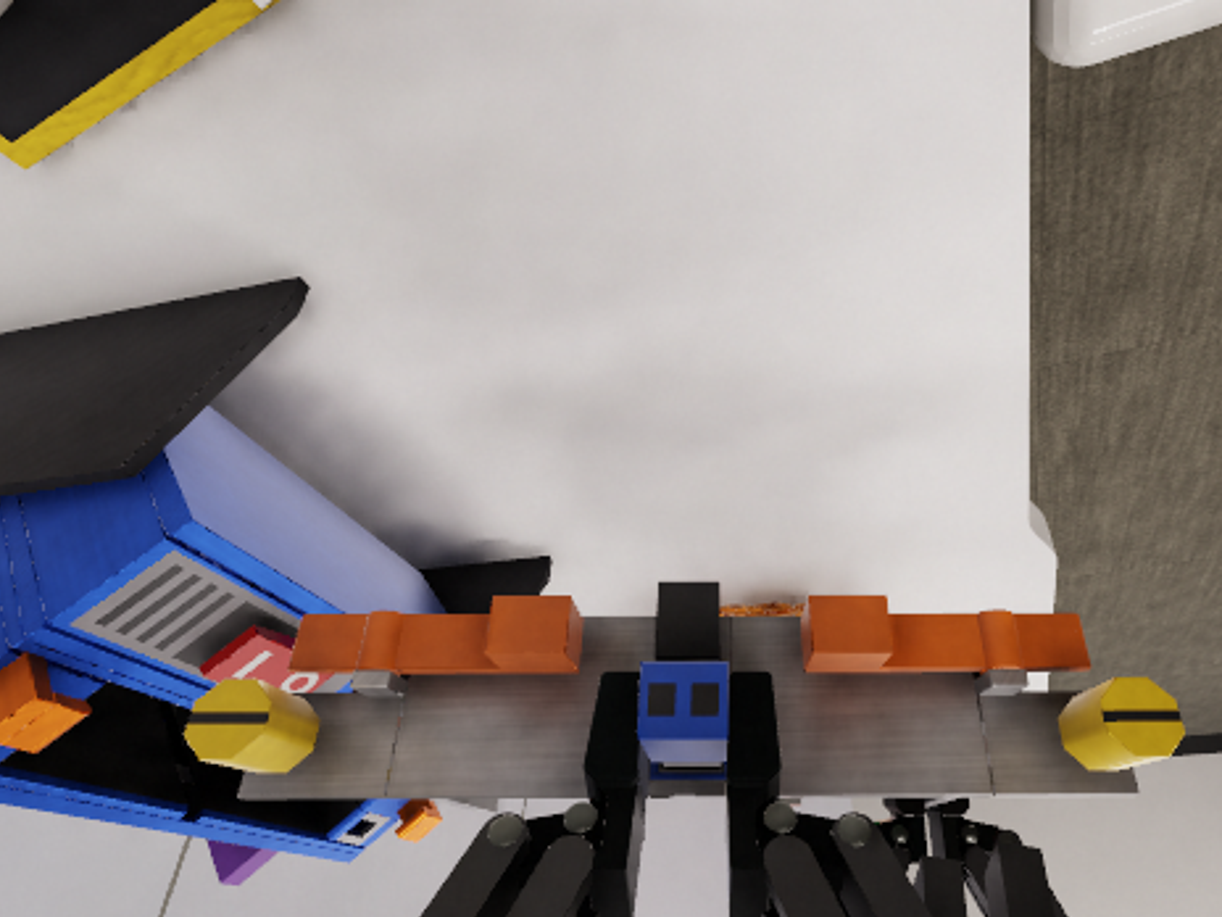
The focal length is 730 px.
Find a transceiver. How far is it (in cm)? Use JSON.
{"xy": [693, 723], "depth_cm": 11.2}
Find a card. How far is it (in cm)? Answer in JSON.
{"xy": [944, 689], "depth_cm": 15.9}
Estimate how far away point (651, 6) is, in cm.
16.8
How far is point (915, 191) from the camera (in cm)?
20.9
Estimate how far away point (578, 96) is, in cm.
18.6
